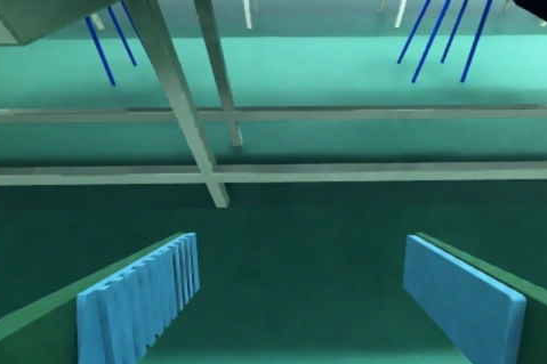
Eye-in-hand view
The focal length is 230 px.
For alignment with pixel <2, 34>, what lateral step should the arm take? No need to be exact.
=> Left by 25 cm.
Describe the move, relative to the hand, that would put the fingertips at pixel <40, 8>. No need to be exact.
=> Left by 24 cm; up by 18 cm; forward by 15 cm.
Is pixel <103, 0> on the left or right of the gripper as seen in the photo?
=> Left.
